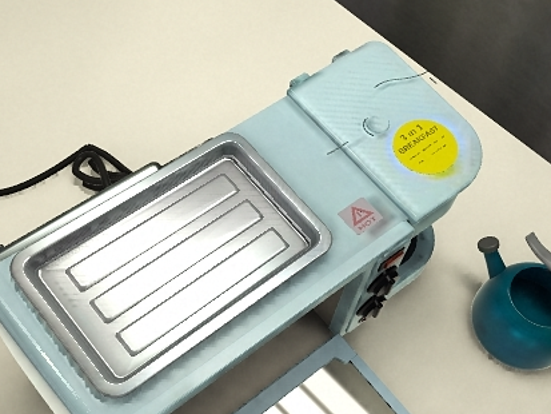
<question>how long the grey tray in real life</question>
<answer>225 millimeters</answer>
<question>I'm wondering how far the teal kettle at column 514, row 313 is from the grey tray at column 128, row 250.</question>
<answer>396 millimeters</answer>
